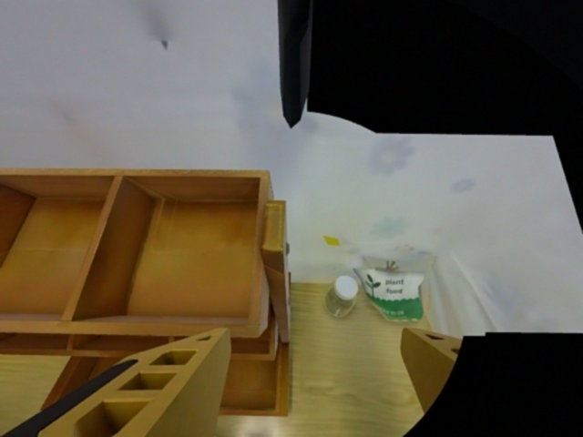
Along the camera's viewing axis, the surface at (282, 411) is 337 mm out.
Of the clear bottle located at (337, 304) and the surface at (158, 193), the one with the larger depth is the clear bottle located at (337, 304).
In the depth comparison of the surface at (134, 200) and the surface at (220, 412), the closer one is the surface at (134, 200).
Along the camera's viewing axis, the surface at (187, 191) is 199 mm out.
